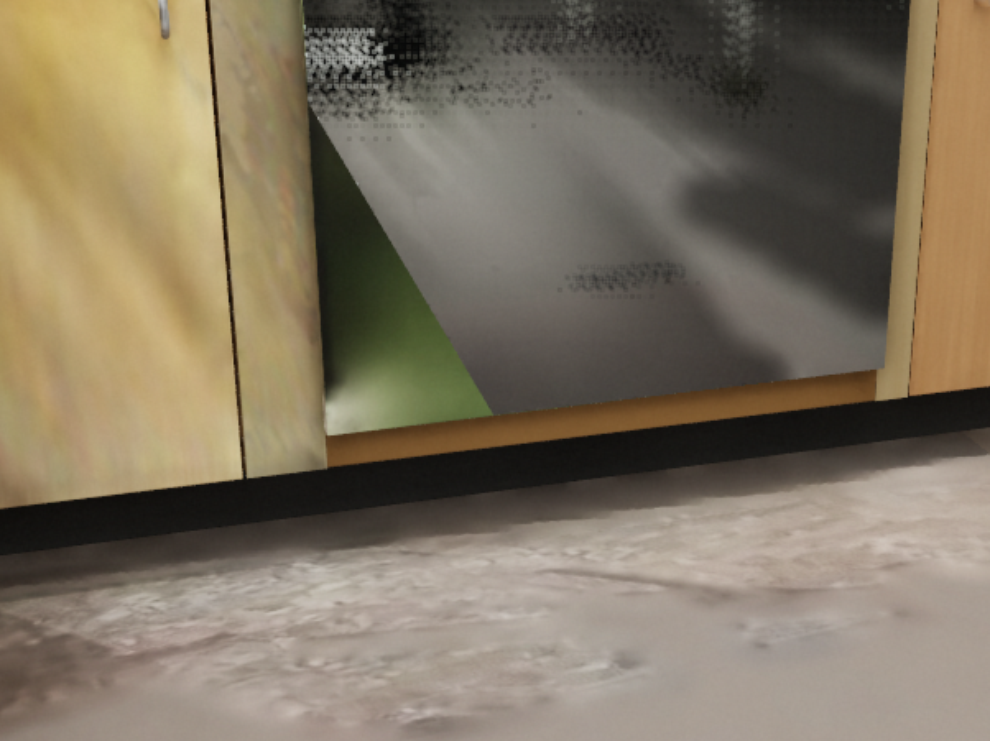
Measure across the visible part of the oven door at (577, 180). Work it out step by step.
True span ≈ 59.9 cm
Edge pixels: (310, 191), (899, 167)
Apparent span = √((899 − 310)² + (191 − 167)²) = 589 px
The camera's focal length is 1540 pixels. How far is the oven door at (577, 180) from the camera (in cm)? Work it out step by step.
Distance = focal length × true span / apparent span = 1540 × 59.9 / 589 = 156.6 cm
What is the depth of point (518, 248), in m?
1.49
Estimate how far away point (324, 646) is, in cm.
139.7
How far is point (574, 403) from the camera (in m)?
1.56
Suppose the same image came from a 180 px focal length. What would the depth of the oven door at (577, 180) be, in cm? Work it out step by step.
Distance = focal length × true span / apparent span = 180 × 59.9 / 589 = 18.3 cm
